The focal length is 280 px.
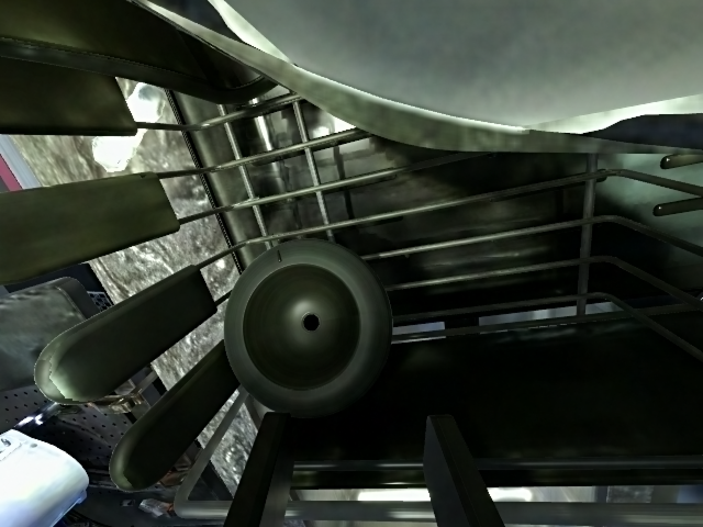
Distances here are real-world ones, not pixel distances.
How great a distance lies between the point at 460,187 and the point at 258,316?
0.516ft

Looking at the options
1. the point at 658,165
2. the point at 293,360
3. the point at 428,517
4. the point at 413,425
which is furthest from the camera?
the point at 658,165

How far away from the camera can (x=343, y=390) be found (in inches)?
5.03

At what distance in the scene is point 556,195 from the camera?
189 mm

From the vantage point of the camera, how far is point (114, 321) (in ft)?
0.337

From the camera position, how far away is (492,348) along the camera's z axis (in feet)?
0.514

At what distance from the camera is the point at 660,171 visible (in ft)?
0.578

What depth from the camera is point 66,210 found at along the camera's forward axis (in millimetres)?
98

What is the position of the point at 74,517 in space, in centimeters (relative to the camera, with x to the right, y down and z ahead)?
(-64.7, 59.4, 64.9)

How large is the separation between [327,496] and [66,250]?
1.914ft

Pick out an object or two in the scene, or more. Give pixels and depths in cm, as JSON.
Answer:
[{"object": "dark grey disc", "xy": [291, 357], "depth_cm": 14.8}]

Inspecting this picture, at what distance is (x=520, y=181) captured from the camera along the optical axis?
0.189m

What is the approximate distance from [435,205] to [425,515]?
13.0 cm

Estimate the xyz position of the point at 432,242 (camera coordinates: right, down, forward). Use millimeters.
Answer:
(62, -16, 212)

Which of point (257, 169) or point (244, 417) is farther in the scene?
point (244, 417)

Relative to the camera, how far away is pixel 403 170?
0.146 metres

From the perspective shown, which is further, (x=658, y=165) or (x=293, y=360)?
(x=658, y=165)

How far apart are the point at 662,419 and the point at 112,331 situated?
0.207 metres
